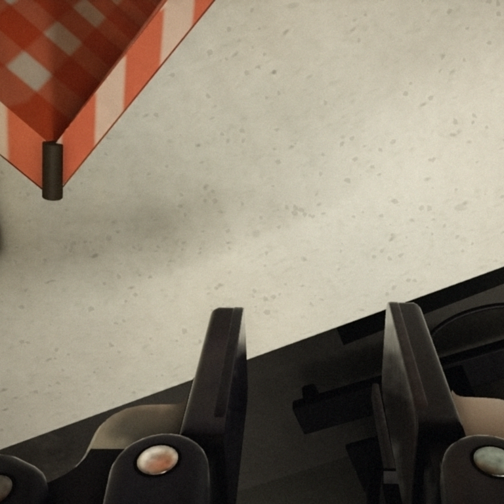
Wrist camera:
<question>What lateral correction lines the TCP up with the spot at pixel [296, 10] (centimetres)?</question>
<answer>0.3 cm left</answer>
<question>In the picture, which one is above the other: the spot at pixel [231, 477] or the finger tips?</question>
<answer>the finger tips</answer>
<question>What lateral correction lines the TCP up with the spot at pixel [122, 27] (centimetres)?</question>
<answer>3.3 cm left</answer>
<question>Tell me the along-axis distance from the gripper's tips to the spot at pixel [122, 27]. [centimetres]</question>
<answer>0.7 cm</answer>
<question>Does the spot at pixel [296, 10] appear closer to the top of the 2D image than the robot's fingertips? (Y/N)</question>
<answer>Y</answer>
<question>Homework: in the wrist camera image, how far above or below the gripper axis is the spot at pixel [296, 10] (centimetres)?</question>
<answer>6.2 cm up</answer>
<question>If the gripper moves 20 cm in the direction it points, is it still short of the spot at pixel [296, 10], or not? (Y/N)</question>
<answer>N</answer>
